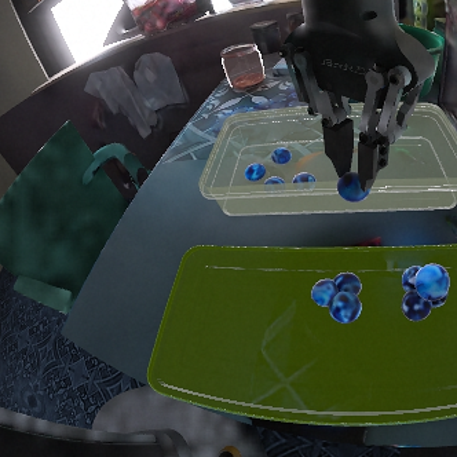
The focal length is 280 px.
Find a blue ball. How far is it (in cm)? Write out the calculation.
Location: (350, 187)
Edges: (342, 176), (361, 200)
Span in pixels = √((361 − 342)² + (200 − 176)²) = 31 px
Actual span ≈ 2.4 cm
Depth = focal length × actual span ÷ span in pixels = 280 × 2.4 ÷ 31 = 21.7 cm
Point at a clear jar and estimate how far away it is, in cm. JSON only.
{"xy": [237, 70], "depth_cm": 54.5}
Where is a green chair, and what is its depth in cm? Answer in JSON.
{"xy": [48, 209], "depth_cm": 71.0}
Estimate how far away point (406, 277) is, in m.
0.212
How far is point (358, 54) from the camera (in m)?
0.120
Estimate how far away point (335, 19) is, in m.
0.105
